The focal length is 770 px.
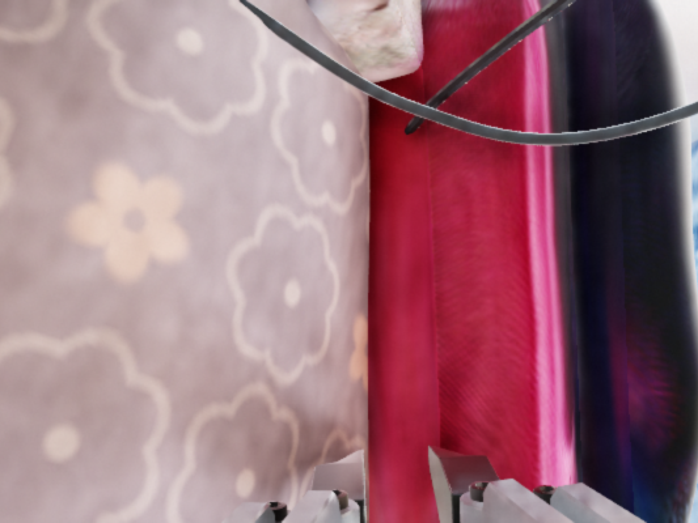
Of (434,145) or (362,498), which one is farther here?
(434,145)

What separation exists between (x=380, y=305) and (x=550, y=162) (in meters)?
0.070

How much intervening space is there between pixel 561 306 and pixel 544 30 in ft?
0.286

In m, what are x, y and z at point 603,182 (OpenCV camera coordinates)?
(0.083, -0.026, 0.251)

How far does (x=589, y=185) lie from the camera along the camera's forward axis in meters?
0.254

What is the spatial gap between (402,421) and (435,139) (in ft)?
0.285

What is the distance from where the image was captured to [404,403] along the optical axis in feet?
0.779

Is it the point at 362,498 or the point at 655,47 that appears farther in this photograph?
the point at 655,47

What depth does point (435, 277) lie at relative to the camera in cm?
23.3

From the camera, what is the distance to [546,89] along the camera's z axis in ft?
0.791

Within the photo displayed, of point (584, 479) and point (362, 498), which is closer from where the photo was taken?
point (362, 498)

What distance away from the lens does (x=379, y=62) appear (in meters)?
0.231

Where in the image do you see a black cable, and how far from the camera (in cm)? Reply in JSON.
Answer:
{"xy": [477, 128], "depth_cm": 21.8}

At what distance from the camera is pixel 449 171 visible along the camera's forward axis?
0.231 meters

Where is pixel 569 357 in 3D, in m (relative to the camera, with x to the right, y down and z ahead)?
(0.072, 0.031, 0.250)

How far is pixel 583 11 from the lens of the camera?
25.9 cm

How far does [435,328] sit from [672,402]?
78mm

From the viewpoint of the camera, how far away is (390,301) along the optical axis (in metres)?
0.238
